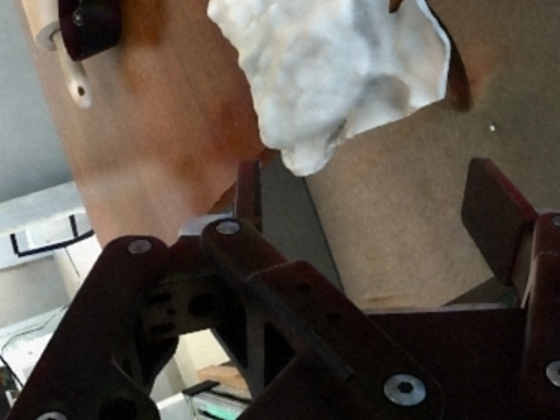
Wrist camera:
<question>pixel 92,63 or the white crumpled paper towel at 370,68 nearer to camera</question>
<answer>the white crumpled paper towel at 370,68</answer>
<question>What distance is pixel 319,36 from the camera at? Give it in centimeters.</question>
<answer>around 23.7cm</answer>
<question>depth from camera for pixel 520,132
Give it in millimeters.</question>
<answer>around 1029mm</answer>
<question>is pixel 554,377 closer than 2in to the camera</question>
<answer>no</answer>
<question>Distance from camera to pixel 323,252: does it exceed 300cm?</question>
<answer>no</answer>
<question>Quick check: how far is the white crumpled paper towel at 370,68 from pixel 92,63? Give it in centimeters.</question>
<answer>around 42.3cm</answer>
